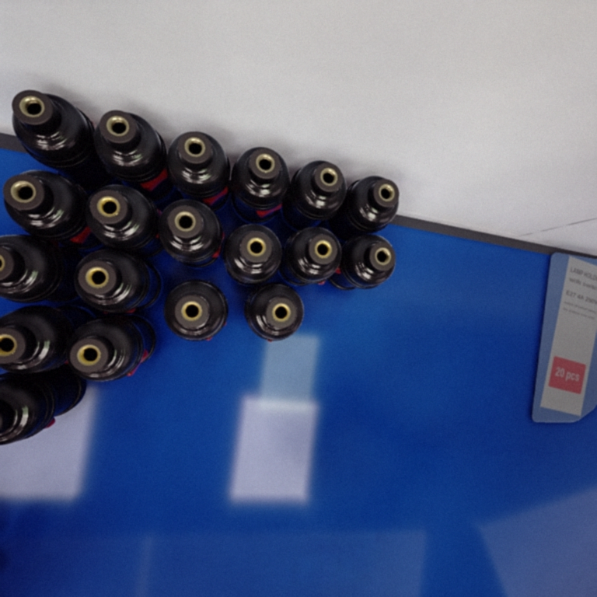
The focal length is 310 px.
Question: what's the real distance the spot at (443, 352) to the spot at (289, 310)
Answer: 18.5 centimetres

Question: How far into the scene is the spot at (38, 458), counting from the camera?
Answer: 22.9 centimetres

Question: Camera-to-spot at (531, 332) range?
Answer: 32.4 centimetres

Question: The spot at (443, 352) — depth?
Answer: 30.2 centimetres

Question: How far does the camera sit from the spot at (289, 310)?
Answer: 19.6 centimetres

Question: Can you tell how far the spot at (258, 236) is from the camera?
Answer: 19.2 centimetres

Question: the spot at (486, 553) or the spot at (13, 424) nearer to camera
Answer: The spot at (13, 424)

